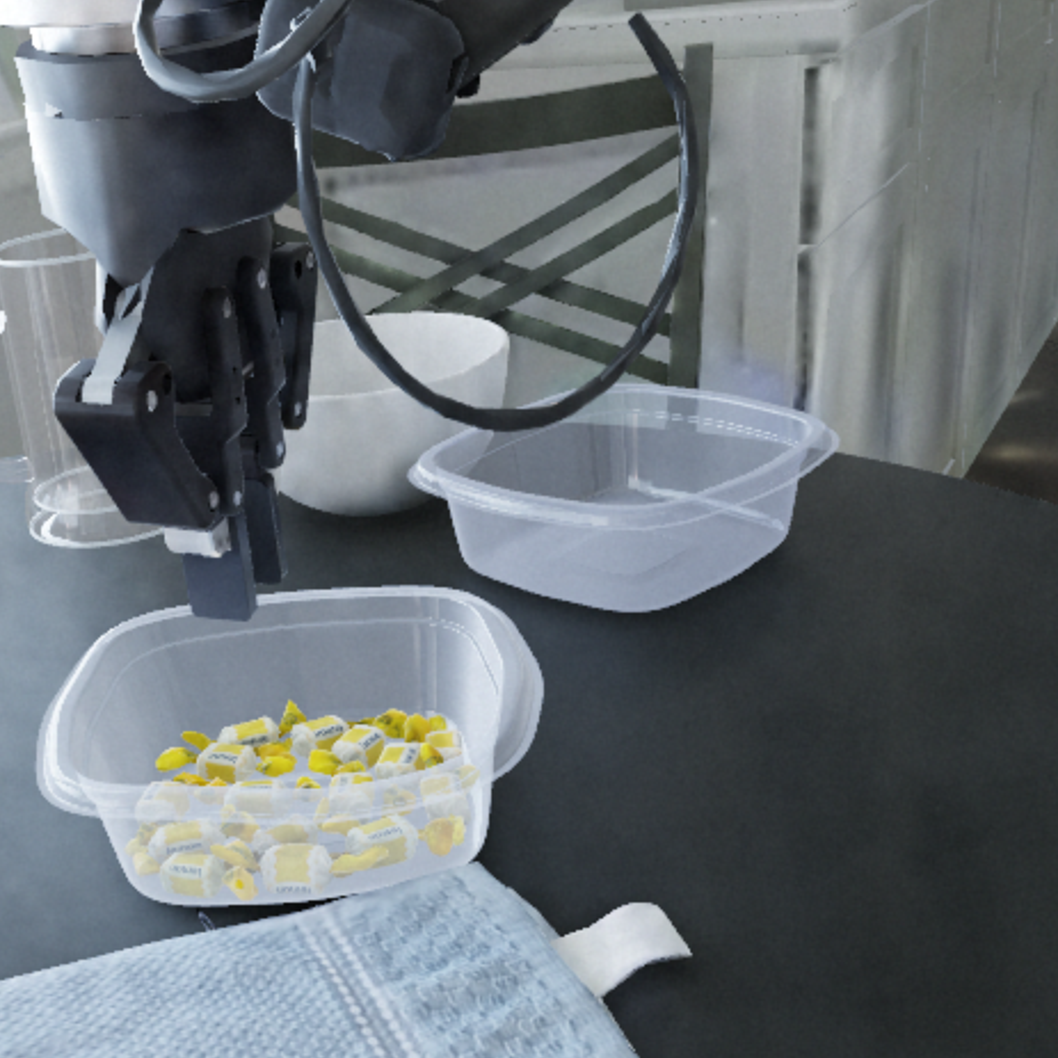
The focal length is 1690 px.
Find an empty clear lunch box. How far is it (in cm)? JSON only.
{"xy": [547, 522], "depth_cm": 73.7}
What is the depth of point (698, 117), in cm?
148.9
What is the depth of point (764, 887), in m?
0.562
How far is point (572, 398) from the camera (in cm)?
38.8
